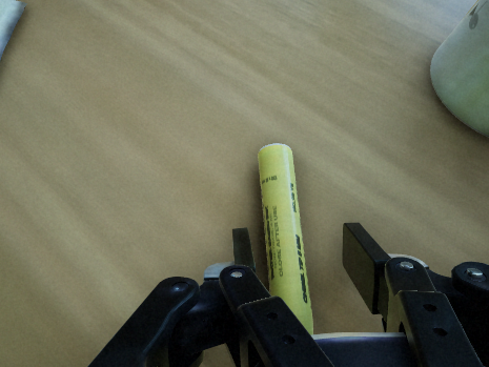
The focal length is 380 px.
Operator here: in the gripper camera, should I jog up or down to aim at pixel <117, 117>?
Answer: up
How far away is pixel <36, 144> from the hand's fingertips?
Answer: 15.6 centimetres
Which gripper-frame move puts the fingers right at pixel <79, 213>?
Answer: 10.7 centimetres to the left, 0.4 centimetres up and 2.7 centimetres forward
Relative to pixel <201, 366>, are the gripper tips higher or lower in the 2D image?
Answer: higher
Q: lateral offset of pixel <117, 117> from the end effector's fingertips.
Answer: 9.6 centimetres to the left
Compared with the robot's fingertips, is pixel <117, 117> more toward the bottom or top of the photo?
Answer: top
